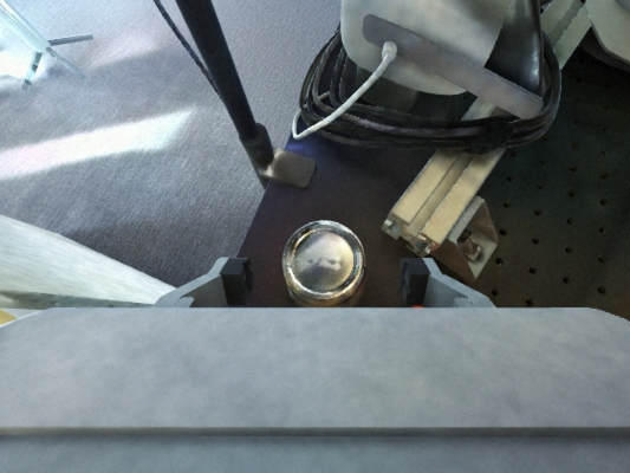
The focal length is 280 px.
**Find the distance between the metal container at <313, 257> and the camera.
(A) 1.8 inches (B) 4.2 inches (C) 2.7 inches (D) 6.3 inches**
D

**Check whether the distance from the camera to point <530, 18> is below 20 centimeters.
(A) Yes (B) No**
A

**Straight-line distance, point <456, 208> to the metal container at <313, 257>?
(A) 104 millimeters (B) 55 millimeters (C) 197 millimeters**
A

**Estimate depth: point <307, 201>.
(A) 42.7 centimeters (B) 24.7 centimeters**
B

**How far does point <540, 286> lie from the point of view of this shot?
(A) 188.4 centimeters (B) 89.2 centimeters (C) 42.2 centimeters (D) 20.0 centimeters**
D

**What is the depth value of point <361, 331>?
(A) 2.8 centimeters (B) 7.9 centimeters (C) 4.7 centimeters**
B

